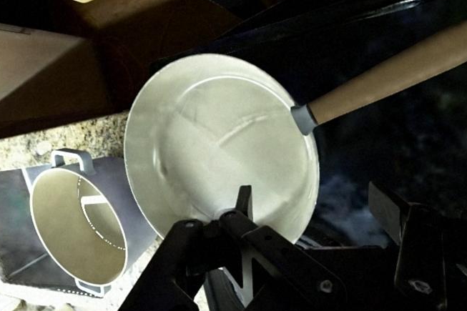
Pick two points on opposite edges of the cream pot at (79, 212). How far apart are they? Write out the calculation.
Actual size ≈ 27.3 cm
Edge pixels: (59, 148), (118, 280)
Size in the image = √((118 − 59)² + (280 − 148)²) = 145 px
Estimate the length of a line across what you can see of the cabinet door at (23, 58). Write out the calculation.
Actual size ≈ 45.4 cm
Edge pixels: (20, 26), (31, 117)
Size in the image = √((31 − 20)² + (117 − 26)²) = 92 px
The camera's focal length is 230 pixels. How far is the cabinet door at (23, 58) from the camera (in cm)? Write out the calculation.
Distance = focal length × actual size ÷ size in the image = 230 × 45.4 ÷ 92 = 113.5 cm
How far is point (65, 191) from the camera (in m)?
0.51
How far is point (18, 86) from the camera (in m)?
1.09
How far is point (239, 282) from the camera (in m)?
0.10
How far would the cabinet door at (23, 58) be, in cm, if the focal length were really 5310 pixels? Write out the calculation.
Distance = focal length × actual size ÷ size in the image = 5310 × 45.4 ÷ 92 = 2620.4 cm
